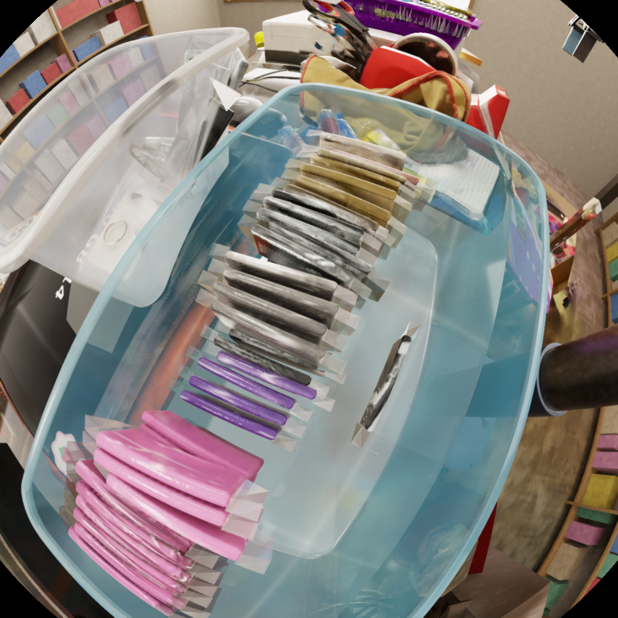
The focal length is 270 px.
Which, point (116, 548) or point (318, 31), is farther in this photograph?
point (318, 31)

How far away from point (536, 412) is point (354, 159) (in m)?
0.591

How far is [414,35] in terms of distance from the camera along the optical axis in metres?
0.196

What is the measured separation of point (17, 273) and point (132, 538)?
0.962ft

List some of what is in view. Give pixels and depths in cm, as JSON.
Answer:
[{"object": "wrapped pink modelling clay bar", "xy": [133, 455], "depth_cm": 8.6}]

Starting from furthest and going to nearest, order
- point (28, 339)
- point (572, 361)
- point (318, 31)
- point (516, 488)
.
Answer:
point (516, 488) → point (572, 361) → point (318, 31) → point (28, 339)

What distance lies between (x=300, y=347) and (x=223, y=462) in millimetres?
71

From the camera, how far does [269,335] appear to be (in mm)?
139

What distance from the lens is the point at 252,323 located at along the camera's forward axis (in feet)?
0.462

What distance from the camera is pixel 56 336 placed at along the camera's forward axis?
0.522 feet

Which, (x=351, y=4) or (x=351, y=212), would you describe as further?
(x=351, y=4)

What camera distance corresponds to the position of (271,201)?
0.539ft

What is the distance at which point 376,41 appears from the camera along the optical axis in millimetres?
259

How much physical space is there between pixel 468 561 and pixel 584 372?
73.5cm

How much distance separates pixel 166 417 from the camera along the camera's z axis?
13.4cm

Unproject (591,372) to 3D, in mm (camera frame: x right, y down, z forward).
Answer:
(454, 102, 264)

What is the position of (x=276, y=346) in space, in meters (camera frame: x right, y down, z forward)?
(-0.019, 0.022, 0.157)

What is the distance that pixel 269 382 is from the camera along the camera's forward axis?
161 mm
